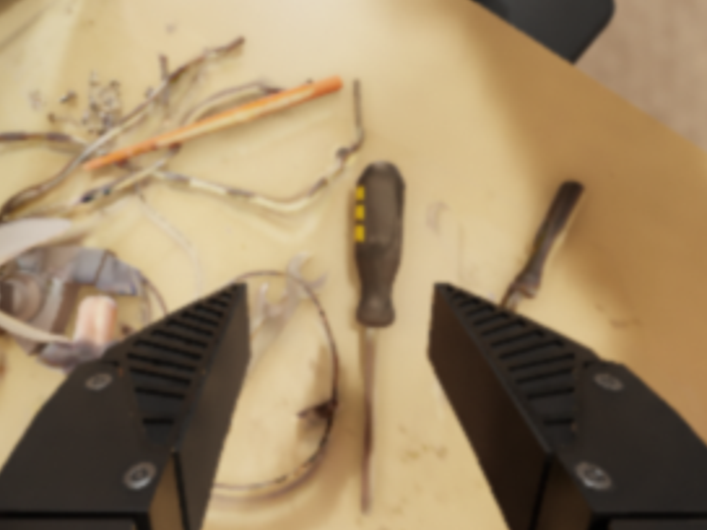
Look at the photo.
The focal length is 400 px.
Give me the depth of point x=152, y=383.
Approx. 7.9 cm
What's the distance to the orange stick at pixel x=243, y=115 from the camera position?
Approx. 24.7 cm
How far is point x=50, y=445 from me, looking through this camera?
Approx. 6.2 cm
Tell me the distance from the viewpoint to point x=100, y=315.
Approx. 20.9 cm
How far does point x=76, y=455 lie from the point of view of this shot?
Approx. 6.1 cm
